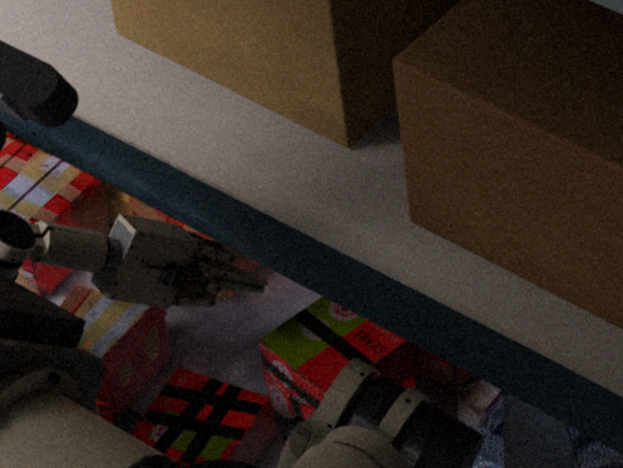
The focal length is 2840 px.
camera range to pixel [73, 27]: 2.88 m
pixel [59, 19] vs pixel [87, 227] farther: pixel [87, 227]
depth at pixel [364, 460]: 2.45 m
